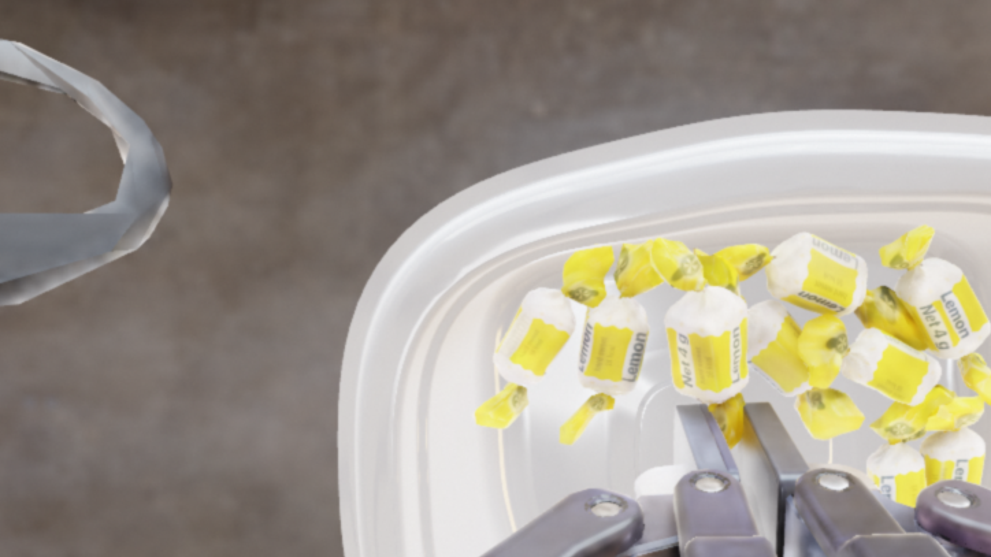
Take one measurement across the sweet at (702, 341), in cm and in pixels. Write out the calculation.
True span ≈ 1.6 cm
Opposite edges: (669, 348), (747, 333)
Span in pixels = √((747 − 669)² + (348 − 333)²) = 79 px
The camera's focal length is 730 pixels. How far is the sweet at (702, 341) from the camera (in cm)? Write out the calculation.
Distance from the camera = focal length × true span ÷ span in pixels = 730 × 1.6 ÷ 79 = 14.8 cm
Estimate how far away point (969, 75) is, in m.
0.170
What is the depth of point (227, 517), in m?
0.203
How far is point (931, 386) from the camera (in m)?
0.177
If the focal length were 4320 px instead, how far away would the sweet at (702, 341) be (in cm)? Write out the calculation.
Distance from the camera = focal length × true span ÷ span in pixels = 4320 × 1.6 ÷ 79 = 87.5 cm
